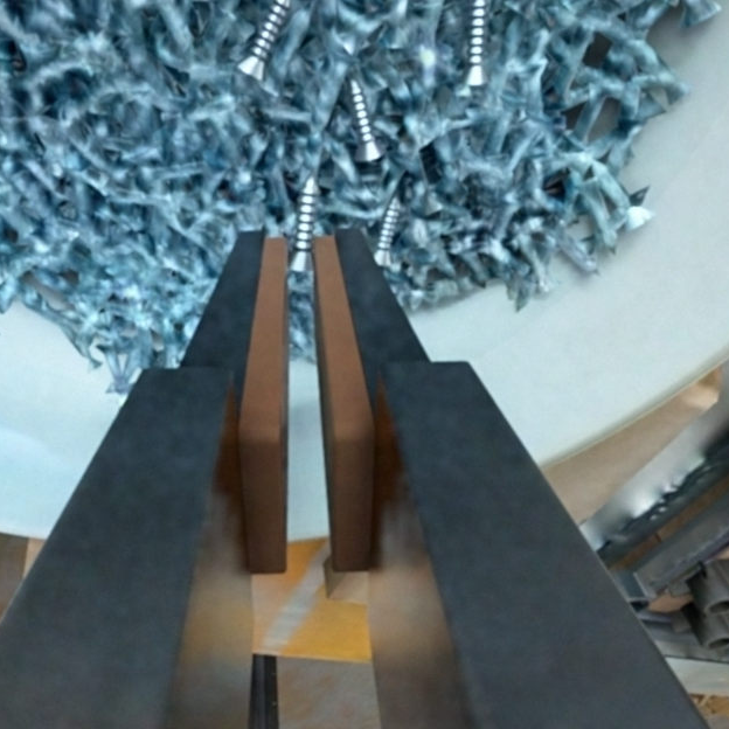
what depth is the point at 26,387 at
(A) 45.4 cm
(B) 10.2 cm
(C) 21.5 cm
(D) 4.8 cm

B

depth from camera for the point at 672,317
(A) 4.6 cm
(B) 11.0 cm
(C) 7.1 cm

B

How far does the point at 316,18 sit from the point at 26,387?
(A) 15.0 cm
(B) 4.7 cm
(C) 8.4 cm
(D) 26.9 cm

C

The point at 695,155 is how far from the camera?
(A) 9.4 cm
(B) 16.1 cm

A

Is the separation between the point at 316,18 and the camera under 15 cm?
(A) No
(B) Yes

B

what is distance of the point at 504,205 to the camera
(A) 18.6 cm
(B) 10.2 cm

B

